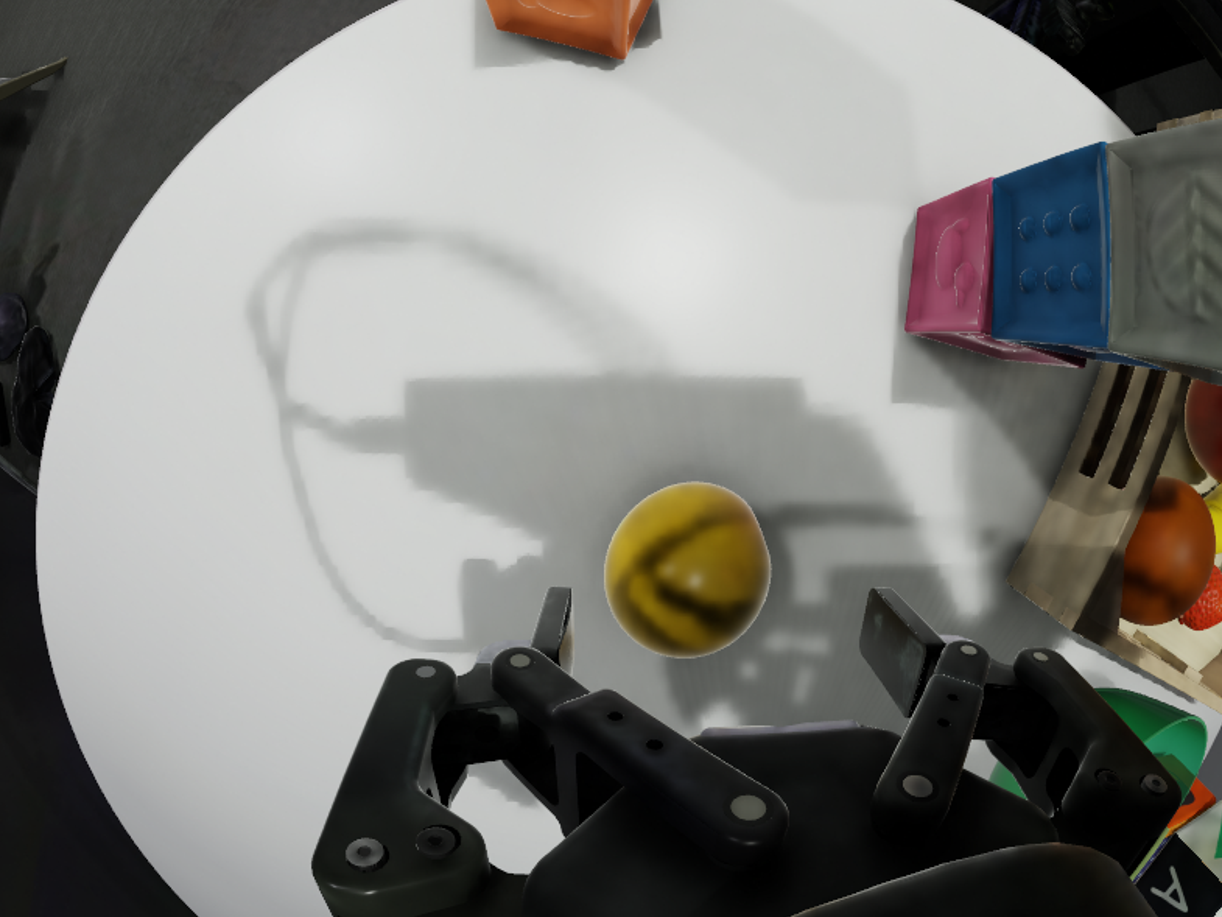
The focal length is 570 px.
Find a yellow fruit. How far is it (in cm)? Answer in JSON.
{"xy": [698, 581], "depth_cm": 16.9}
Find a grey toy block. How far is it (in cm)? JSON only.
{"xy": [1188, 257], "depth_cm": 6.6}
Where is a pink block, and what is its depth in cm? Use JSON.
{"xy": [956, 251], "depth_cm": 16.0}
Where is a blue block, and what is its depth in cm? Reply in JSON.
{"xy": [1056, 263], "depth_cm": 11.3}
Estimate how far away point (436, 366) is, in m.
0.202
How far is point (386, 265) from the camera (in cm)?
19.0
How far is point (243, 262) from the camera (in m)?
0.186
